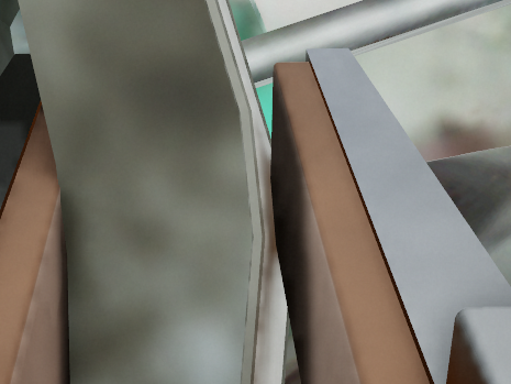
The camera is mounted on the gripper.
> left or right for the steel bar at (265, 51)
right
> Suppose you drive the end effector forward by 0.064 m. Would you still come up short of the steel bar? Reply YES or NO.
YES.
